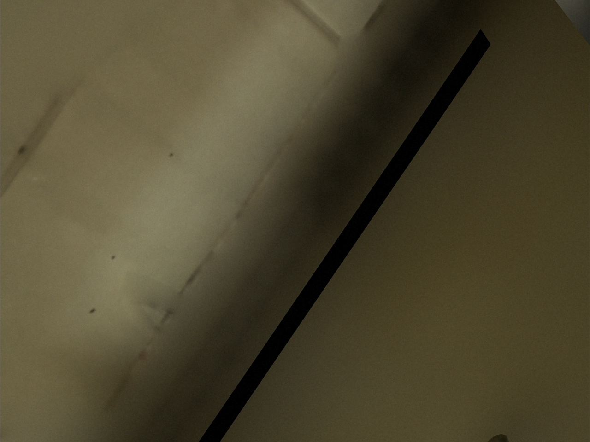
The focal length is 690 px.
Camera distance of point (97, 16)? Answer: Roughly 16.3 inches
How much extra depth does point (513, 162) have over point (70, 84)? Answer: Roughly 7.1 inches
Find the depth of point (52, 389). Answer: Roughly 18.4 inches
